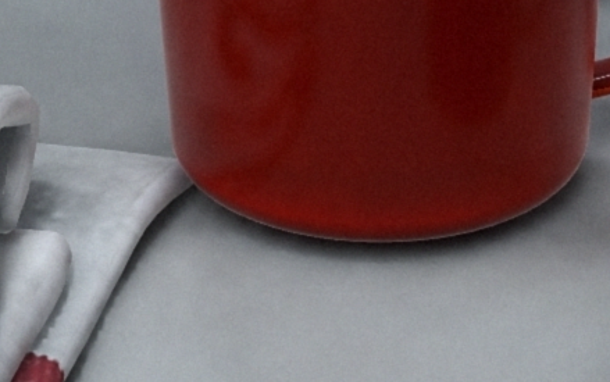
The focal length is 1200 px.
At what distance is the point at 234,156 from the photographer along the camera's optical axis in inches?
8.19

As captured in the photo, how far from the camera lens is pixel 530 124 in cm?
20.4

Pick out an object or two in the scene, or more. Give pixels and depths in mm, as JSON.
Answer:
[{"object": "red mug", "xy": [393, 50], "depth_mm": 188}]

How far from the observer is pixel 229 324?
0.193m

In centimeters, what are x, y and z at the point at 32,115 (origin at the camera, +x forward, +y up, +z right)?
(20.2, 1.3, -4.7)

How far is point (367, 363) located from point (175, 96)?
0.064 metres

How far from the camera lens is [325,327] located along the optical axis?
0.192 meters

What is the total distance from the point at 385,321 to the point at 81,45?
14.0cm

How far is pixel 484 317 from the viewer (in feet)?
0.637

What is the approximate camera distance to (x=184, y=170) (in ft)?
0.741

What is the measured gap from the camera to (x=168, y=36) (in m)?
0.214

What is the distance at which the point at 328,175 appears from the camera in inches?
7.90

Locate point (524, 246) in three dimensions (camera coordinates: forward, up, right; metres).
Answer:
(0.212, -0.009, 0.038)
